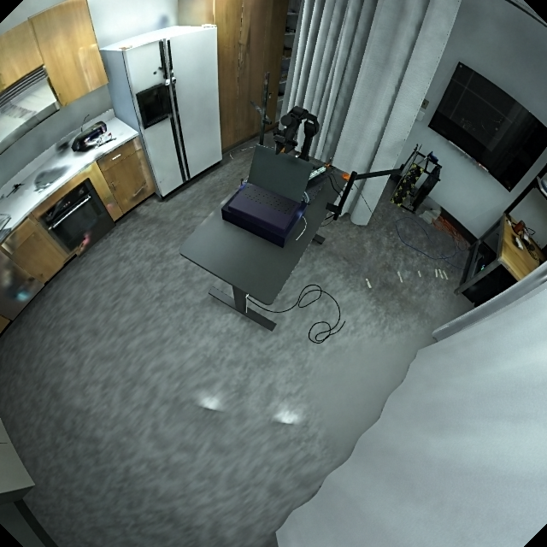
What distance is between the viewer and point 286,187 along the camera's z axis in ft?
4.451

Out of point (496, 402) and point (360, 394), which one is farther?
point (360, 394)

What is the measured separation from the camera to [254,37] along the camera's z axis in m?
1.841

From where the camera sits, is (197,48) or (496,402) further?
(197,48)

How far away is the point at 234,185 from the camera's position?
107.96 inches

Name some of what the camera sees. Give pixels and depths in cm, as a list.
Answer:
- laptop [273,210]: 133.7 cm
- kitchen cabinet door [126,184]: 212.8 cm
- tall wooden cupboard door [249,23]: 165.7 cm
- dark box [255,227]: 135.6 cm
- kitchen drawer [103,167]: 178.5 cm

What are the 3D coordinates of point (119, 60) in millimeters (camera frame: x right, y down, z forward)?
(-1177, -1628, 1204)

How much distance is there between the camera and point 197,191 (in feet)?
8.753

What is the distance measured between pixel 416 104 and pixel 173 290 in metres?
2.451

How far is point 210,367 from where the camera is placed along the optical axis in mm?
1871

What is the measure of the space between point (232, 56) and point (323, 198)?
73.79 inches

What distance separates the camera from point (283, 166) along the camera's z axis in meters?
1.296

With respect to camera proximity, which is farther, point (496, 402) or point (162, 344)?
point (162, 344)

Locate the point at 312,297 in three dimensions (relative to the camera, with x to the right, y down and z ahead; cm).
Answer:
(34.1, 20.6, 221.2)

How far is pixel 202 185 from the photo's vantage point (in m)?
2.715

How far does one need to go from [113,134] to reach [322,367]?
9.192 ft

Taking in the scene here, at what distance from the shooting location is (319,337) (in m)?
2.054

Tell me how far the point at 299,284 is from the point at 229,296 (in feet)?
2.048
